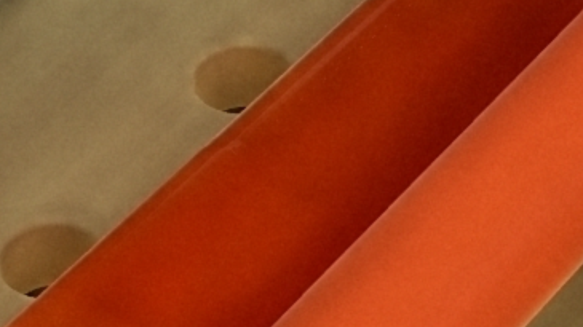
I'd like the distance from the camera to the spot at pixel column 334, row 270. I need it in m. Answer: Roughly 0.416 m
From where this photo was taken, how far away is the spot at pixel column 50, row 7? I need it in m. Answer: Roughly 0.531 m
the depth at the spot at pixel column 128, row 120? I need it in m. Answer: Roughly 0.515 m
camera to the spot at pixel column 58, row 110 distance pls
I need it in m. Answer: Roughly 0.516 m
How far is the spot at pixel column 390, row 58 from me, looking through this camera? I need it in m. Answer: Roughly 0.503 m
